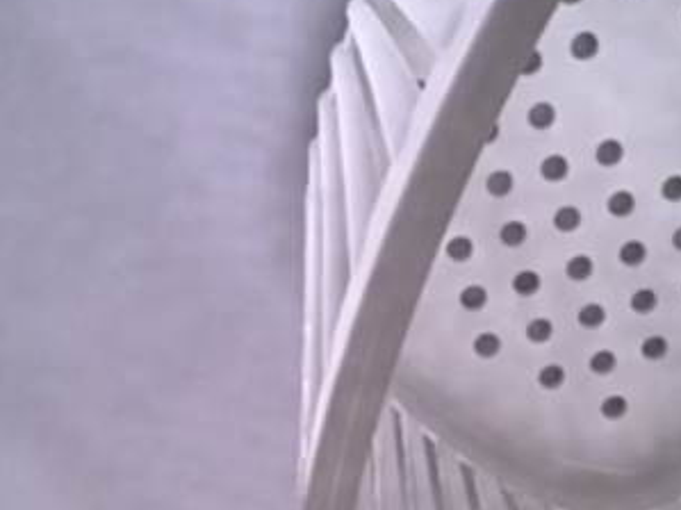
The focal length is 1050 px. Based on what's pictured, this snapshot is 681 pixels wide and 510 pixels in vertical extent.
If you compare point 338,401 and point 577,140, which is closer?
point 338,401

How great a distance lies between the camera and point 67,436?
0.165 m

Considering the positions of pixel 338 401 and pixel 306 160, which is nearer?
pixel 338 401

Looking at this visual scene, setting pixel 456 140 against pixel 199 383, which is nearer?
pixel 456 140

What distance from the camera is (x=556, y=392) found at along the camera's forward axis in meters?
0.166

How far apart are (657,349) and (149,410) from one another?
0.261 feet

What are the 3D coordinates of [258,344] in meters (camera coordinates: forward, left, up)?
(0.162, 0.013, -0.013)

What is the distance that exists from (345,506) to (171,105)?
0.095 metres

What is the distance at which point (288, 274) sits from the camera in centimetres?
15.8

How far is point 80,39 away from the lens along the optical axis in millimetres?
142

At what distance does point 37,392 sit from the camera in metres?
0.161

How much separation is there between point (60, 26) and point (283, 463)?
0.249 feet

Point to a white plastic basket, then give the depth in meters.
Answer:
(360,308), 0.058 meters

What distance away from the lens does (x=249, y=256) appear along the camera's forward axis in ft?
0.512

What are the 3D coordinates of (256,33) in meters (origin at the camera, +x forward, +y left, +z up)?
(0.144, 0.012, 0.031)

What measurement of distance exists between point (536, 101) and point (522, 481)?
0.058 m

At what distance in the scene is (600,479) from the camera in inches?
6.74

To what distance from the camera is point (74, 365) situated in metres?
0.160
